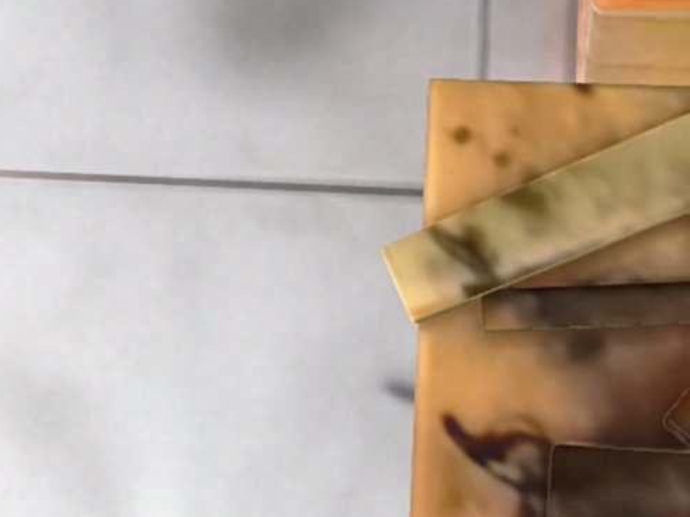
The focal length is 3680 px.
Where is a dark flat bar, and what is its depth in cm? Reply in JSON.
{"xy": [606, 301], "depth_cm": 149.6}
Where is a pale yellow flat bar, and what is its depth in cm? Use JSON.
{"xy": [616, 194], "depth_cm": 150.9}
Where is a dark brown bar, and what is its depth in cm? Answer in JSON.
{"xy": [631, 495], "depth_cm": 146.3}
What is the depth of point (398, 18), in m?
2.526
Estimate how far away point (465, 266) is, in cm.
150.4
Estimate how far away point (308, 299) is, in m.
2.466
